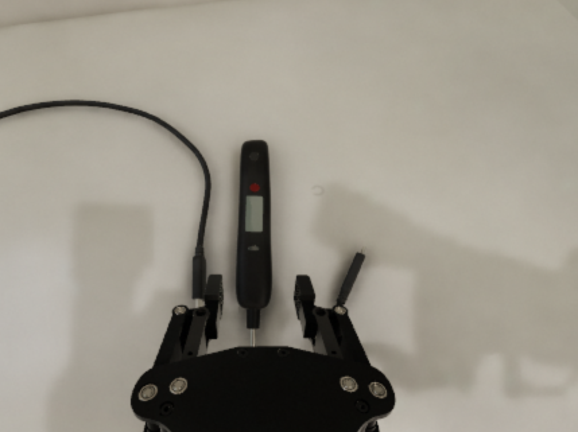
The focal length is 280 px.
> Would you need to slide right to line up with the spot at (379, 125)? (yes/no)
Yes.
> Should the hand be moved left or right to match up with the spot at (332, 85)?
It's right for the spot at (332, 85).
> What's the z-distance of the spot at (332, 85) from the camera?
268 millimeters or so.
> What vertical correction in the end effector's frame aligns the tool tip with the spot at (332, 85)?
It's 99 millimeters up in the gripper's frame.
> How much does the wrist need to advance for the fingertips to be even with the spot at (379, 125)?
Close to 144 millimeters.
